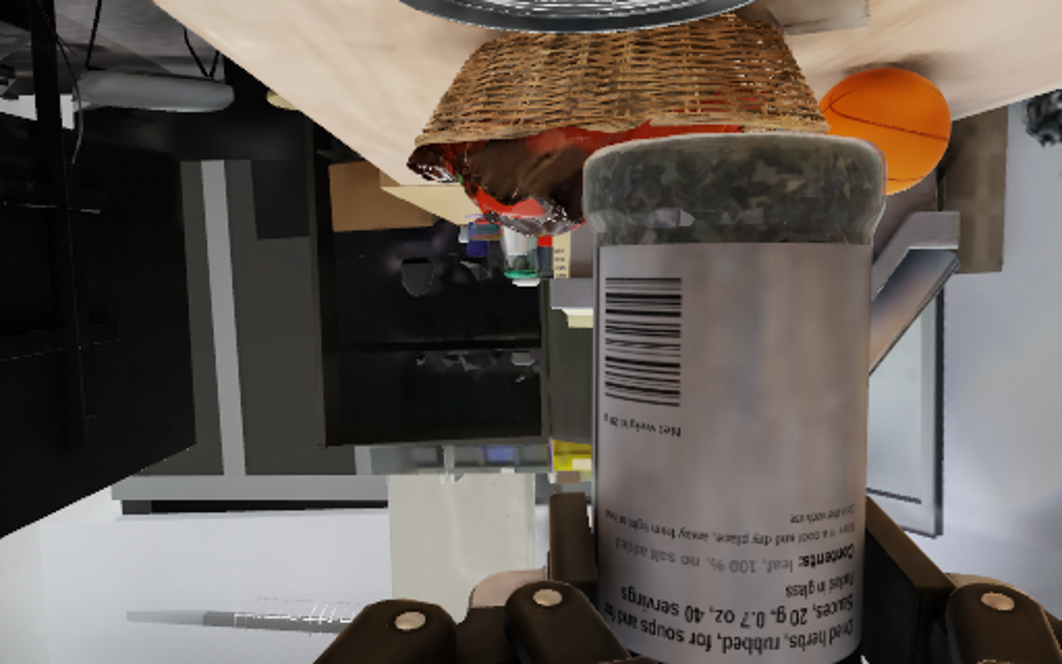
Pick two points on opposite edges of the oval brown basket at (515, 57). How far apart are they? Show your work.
Real size ~ 18.0 cm
Edges: (450, 84), (802, 73)
Apparent size = sqrt((802 - 450)**2 + (84 - 73)**2) = 352 px
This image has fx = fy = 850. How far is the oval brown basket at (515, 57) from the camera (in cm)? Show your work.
Distance = focal length * real size / apparent size = 850 * 18.0 / 352 = 43.5 cm
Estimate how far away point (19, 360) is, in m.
1.65
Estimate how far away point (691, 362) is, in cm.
12.5
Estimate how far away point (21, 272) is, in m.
1.66
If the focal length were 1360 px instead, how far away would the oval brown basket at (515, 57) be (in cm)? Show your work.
Distance = focal length * real size / apparent size = 1360 * 18.0 / 352 = 69.5 cm
